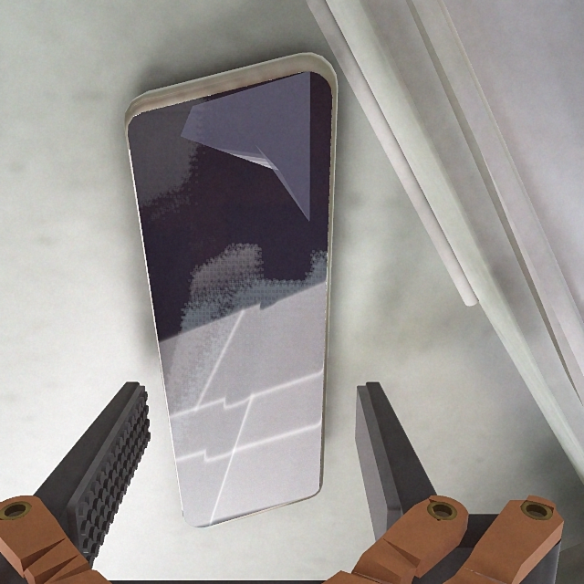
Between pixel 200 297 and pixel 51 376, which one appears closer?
pixel 200 297

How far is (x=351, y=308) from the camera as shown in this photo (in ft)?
0.645

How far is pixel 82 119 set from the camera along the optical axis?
15.5 centimetres

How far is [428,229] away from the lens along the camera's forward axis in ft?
0.593

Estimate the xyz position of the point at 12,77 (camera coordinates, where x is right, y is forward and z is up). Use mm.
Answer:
(-72, 148, 55)

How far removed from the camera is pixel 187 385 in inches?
7.58

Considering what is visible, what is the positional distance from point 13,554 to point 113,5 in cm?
12.4

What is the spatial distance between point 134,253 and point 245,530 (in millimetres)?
140

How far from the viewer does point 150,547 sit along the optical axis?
9.86 inches

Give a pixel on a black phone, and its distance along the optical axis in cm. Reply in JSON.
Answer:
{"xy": [206, 201], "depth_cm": 15.8}

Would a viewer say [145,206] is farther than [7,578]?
Yes

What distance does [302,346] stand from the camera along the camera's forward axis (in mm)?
182

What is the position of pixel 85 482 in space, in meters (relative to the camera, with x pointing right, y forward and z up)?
(-0.048, 0.135, -0.045)

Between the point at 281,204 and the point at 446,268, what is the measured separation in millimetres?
65

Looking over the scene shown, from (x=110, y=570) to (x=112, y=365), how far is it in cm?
11.5

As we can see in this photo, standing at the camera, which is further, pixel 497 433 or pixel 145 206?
pixel 497 433

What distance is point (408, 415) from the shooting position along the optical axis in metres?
0.226

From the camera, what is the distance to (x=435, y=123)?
4.41 inches
